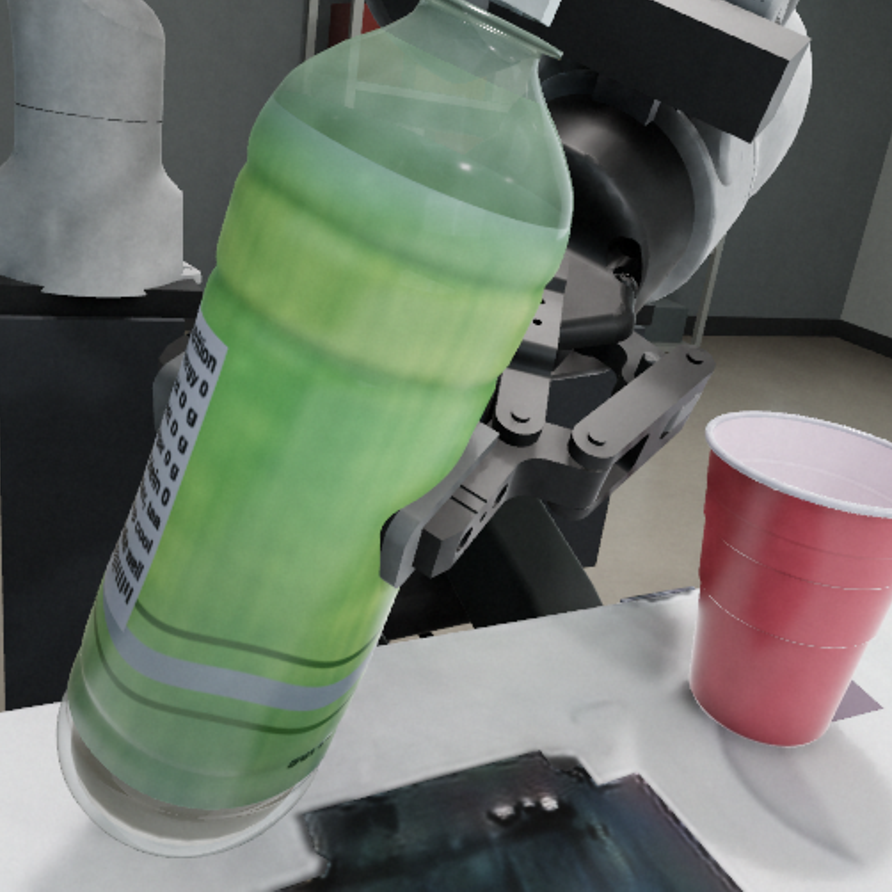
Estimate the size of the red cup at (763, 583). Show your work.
Real span ≈ 13.0 cm
Edge pixels: (697, 701), (851, 428)
Span in the image = √((851 − 697)² + (701 − 428)²) = 313 px
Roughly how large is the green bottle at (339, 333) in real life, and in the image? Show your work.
Real span ≈ 19.1 cm
Edge pixels: (102, 829), (493, 14)
Span in the image = √((493 − 102)² + (829 − 14)²) = 904 px
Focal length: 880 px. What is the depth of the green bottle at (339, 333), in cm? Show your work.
Distance = focal length × real span / span in the image = 880 × 19.1 / 904 = 18.6 cm
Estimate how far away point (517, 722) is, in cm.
33.6
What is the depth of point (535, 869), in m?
0.272
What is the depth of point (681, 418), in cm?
24.4
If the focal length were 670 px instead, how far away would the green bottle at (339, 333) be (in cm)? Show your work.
Distance = focal length × real span / span in the image = 670 × 19.1 / 904 = 14.2 cm
